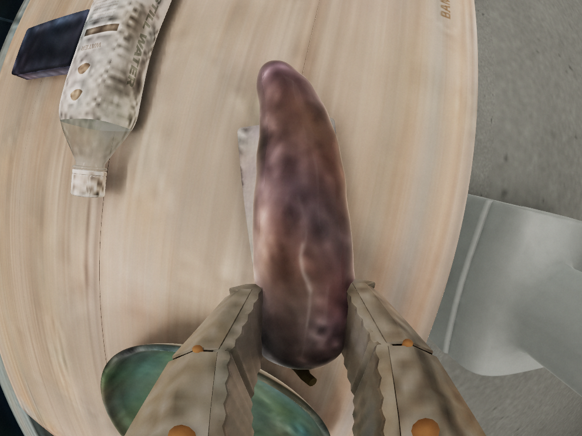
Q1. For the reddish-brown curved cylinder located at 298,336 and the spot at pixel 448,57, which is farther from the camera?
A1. the spot at pixel 448,57

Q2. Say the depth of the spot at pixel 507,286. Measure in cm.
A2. 37.9 centimetres

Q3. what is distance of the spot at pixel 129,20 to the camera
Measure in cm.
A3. 13.8 centimetres

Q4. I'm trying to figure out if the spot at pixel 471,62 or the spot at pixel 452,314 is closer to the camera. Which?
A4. the spot at pixel 471,62

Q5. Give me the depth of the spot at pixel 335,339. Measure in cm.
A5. 9.6 centimetres

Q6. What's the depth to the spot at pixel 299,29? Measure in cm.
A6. 18.0 centimetres

